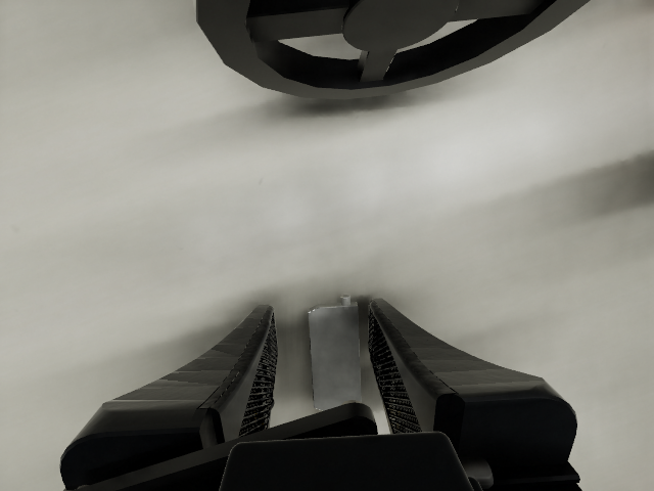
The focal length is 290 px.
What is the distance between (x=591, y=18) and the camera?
11.6 cm

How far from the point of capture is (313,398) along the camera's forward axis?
12.8 cm

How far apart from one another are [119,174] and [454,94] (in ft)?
0.463

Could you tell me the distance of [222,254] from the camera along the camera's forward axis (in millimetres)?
124

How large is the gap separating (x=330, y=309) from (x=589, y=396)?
0.133 m

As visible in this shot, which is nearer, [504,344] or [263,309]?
[263,309]

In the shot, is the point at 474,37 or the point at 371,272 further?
the point at 371,272

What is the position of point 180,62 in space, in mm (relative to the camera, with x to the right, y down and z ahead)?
(-58, -72, 113)

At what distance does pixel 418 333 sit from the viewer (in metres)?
0.086

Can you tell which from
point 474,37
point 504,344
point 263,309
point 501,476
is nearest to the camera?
point 501,476

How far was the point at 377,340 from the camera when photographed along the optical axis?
0.104 metres

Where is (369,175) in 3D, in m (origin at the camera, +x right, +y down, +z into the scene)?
(0.018, -0.029, 0.121)

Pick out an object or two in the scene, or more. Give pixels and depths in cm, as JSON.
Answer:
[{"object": "flat rectangular block", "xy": [342, 386], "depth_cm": 12.8}]

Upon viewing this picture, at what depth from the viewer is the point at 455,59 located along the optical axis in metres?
0.083

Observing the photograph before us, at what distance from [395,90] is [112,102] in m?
0.110

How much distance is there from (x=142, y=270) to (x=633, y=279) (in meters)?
0.219

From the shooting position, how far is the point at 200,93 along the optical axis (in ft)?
0.377

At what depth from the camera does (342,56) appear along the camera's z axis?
0.376ft
